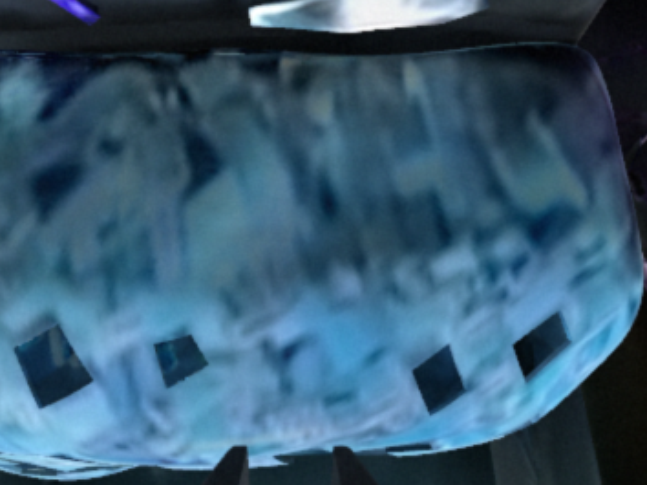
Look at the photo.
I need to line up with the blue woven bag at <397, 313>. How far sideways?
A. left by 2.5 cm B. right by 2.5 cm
B
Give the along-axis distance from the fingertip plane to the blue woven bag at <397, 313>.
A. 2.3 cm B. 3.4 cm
B
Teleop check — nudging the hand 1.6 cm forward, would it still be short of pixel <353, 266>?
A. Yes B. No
A
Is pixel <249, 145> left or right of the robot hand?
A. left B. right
A
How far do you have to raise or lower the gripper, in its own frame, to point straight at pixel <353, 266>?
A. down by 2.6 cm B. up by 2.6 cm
B
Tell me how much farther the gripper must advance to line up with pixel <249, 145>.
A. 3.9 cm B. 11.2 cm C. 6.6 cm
C
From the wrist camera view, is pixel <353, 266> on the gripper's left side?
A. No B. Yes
A
